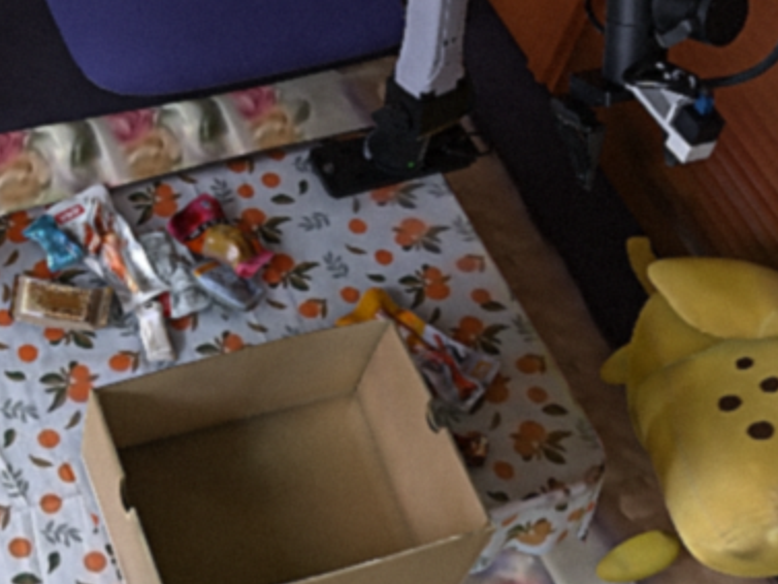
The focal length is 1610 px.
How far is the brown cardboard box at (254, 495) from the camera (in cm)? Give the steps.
Real size: about 33.4 cm
Endpoints: (109, 539), (451, 437)
Size in pixels = sqrt((451 - 109)^2 + (539 - 437)^2) = 357 px
Depth = focal length * real size / size in pixels = 1610 * 33.4 / 357 = 150.6 cm
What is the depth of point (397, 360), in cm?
157.8
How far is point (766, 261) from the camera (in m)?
2.054
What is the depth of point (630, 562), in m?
1.855
